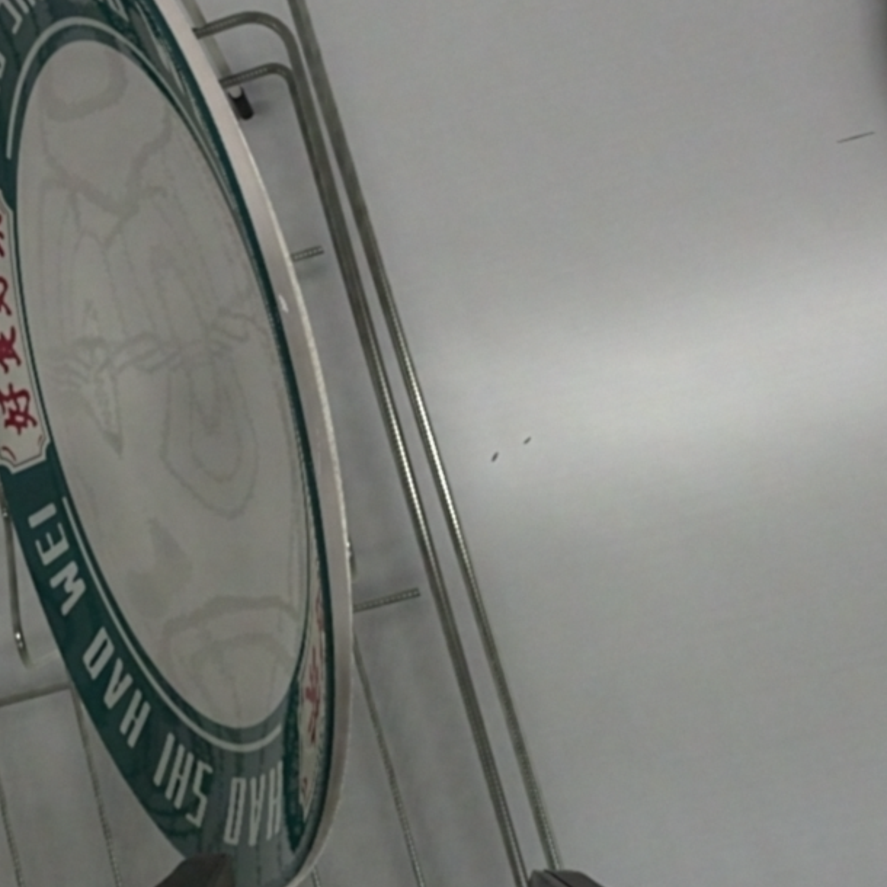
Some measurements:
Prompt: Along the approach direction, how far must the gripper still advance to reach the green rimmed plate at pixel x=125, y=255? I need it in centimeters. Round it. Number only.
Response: 10

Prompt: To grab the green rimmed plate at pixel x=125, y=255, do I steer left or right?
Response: left

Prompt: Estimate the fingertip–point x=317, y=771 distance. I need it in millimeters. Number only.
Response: 15

